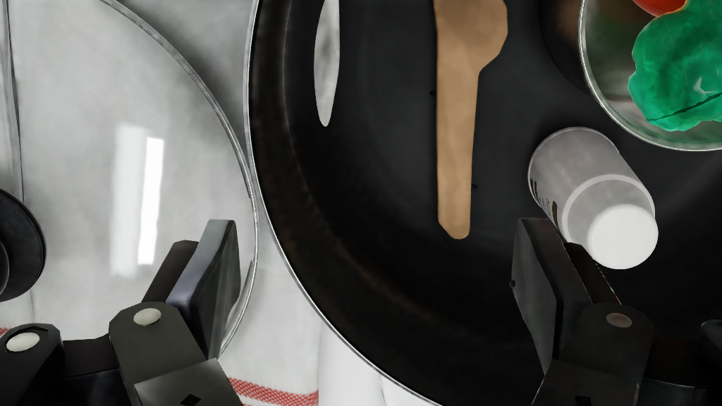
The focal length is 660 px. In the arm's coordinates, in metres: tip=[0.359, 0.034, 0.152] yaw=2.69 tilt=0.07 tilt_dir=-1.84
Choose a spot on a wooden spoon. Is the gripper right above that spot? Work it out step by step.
Wooden spoon: at (476, 46)
Where the gripper would land: (372, 103)
Gap right in the picture ≈ 0.045 m
Gap up in the picture ≈ 0.026 m
Picture right, in the arm's axes = (cos(yaw), sin(yaw)) = (cos(2.69), sin(2.69)) = (-0.900, 0.436)
Picture up, in the arm's axes = (-sin(yaw), cos(yaw)) = (-0.436, -0.900)
Move = gap right × picture right + gap up × picture up = 0.045 × (-0.900, 0.436) + 0.026 × (-0.436, -0.900) = (-0.052, -0.004) m
New position = tip + move = (0.359, 0.034) + (-0.052, -0.004) = (0.307, 0.030) m
Distance to move = √((-0.052)² + (-0.004)²) = 0.052 m
Lined up (within 0.02 m)? 0.052 ≥ 0.02, so no
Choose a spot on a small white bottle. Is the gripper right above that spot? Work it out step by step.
Small white bottle: at (603, 189)
Where the gripper would land: (372, 103)
Gap right in the picture ≈ 0.088 m
Gap up in the picture ≈ -0.019 m
Picture right, in the arm's axes = (cos(yaw), sin(yaw)) = (cos(2.69), sin(2.69)) = (-0.900, 0.436)
Picture up, in the arm's axes = (-sin(yaw), cos(yaw)) = (-0.436, -0.900)
Move = gap right × picture right + gap up × picture up = 0.088 × (-0.900, 0.436) + (-0.019) × (-0.436, -0.900) = (-0.071, 0.055) m
New position = tip + move = (0.359, 0.034) + (-0.071, 0.055) = (0.288, 0.089) m
Distance to move = √((-0.071)² + 0.055²) = 0.090 m
Lined up (within 0.02 m)? 0.090 ≥ 0.02, so no
